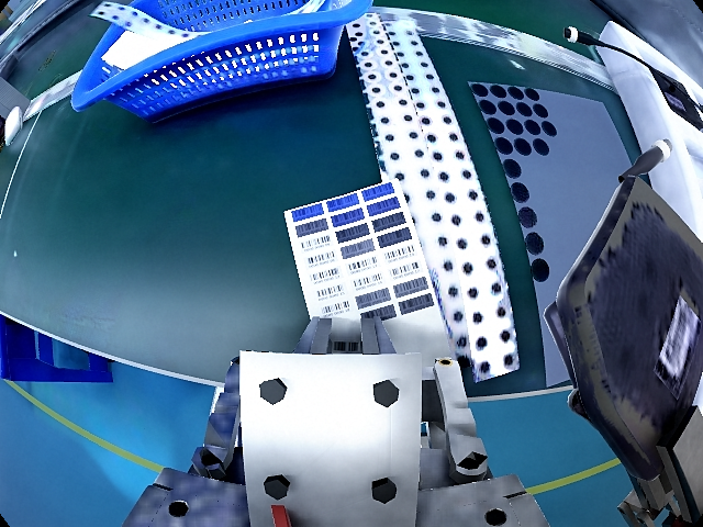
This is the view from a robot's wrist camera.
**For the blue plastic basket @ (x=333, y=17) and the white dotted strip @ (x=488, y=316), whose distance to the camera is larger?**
The white dotted strip

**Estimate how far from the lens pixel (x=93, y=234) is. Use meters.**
0.205 metres

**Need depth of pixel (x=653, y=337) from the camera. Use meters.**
0.068 metres

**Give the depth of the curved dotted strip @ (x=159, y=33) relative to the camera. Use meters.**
0.204 metres

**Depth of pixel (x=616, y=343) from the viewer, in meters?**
0.072 metres

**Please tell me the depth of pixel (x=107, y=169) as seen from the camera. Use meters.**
0.217 metres

